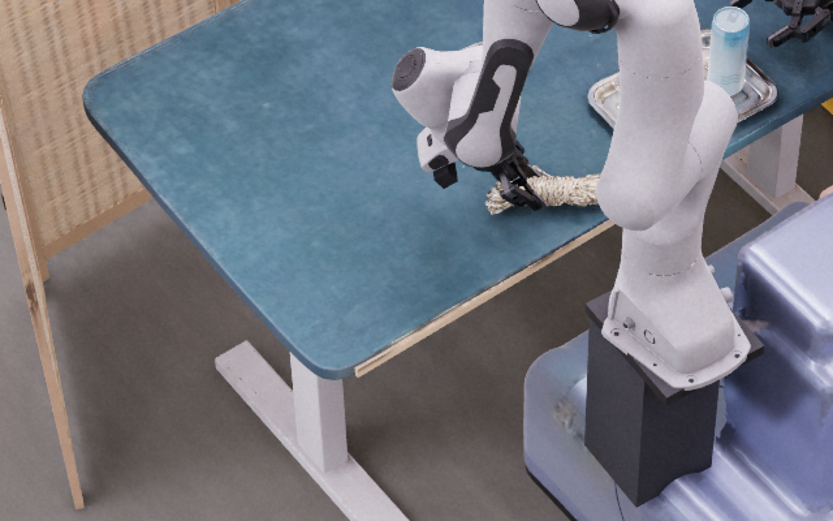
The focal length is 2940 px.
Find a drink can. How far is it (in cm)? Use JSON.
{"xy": [723, 68], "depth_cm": 446.1}
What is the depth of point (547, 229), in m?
4.356
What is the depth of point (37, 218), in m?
5.175
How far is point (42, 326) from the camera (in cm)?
461.1
